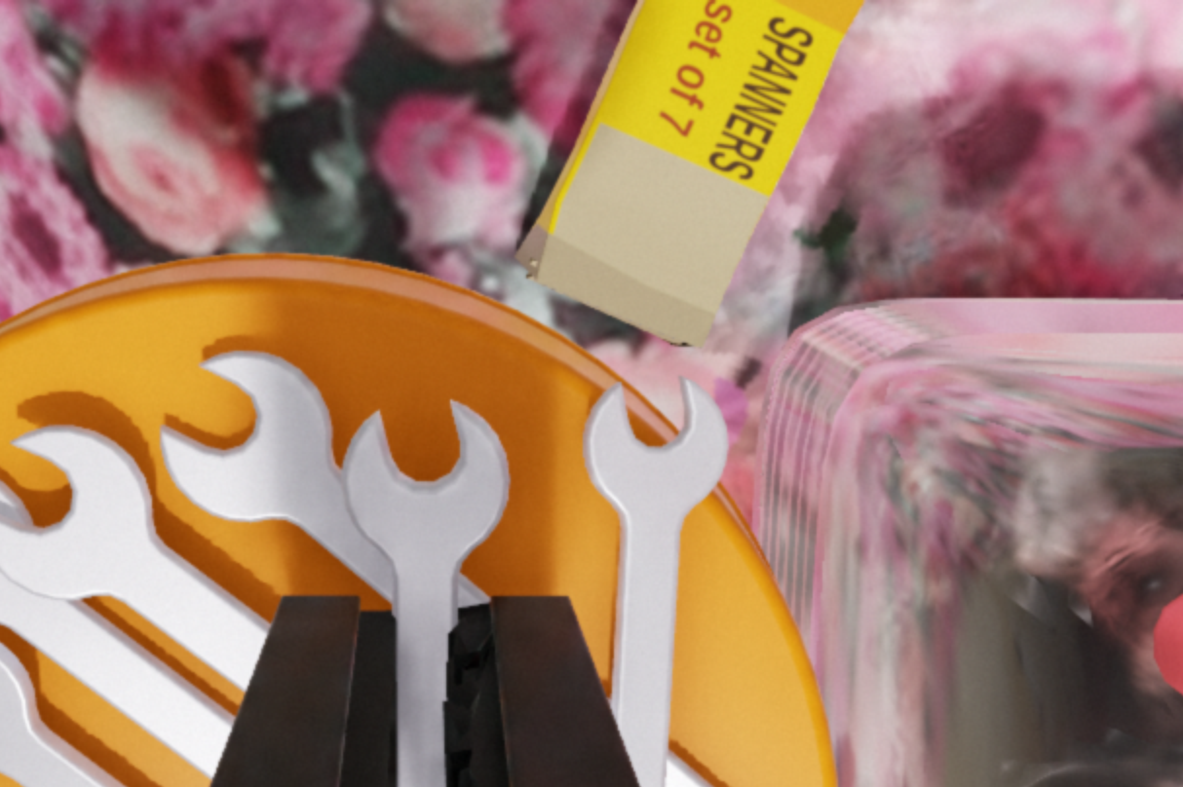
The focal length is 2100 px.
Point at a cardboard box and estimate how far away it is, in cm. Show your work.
Position in the image: (733, 73)
Edges: (596, 93), (779, 178)
Apparent size = √((779 - 596)² + (178 - 93)²) = 202 px
Actual size ≈ 3.7 cm
Depth = focal length · actual size / apparent size = 2100 · 3.7 / 202 = 38.5 cm
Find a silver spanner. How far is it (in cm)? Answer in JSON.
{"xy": [121, 548], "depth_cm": 19.2}
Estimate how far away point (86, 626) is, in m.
0.20
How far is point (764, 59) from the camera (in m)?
0.38
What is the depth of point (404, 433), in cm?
19.4
